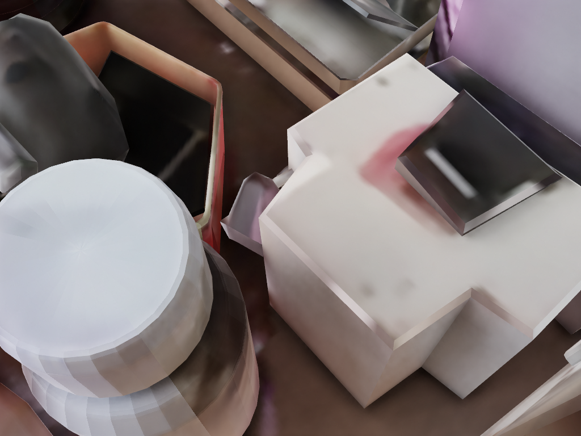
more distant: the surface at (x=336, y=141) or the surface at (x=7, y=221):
the surface at (x=336, y=141)
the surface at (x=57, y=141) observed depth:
19.0 cm
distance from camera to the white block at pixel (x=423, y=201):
16.6 cm
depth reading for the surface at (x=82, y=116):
19.4 cm
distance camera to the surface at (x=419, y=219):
16.3 cm
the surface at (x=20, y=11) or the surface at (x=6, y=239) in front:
the surface at (x=6, y=239)
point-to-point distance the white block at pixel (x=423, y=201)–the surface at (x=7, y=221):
9.5 cm
